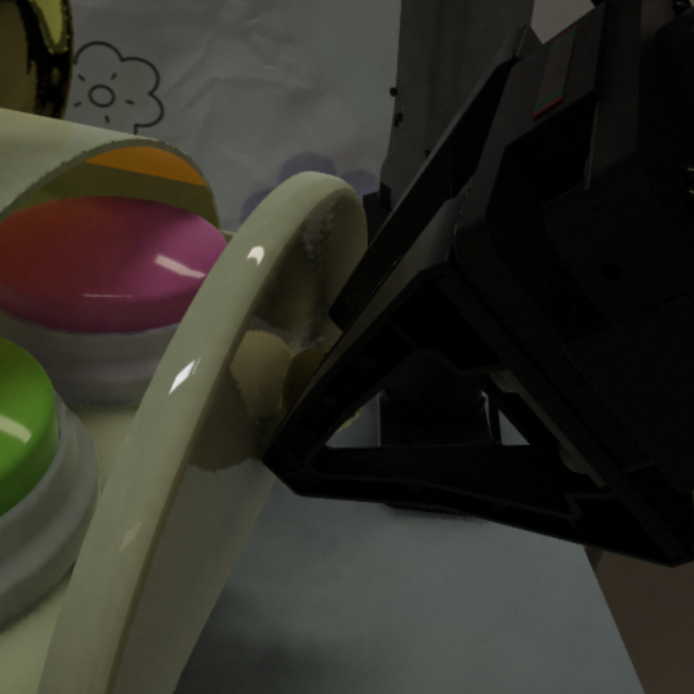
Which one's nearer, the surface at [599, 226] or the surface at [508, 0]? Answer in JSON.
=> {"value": "surface at [599, 226]"}
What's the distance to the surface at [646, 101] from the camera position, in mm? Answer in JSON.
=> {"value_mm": 108}
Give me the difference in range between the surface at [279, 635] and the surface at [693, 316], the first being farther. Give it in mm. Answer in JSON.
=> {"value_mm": 280}
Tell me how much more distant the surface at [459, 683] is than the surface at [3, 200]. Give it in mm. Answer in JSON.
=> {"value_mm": 212}
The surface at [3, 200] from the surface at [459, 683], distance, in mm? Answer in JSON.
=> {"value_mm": 304}
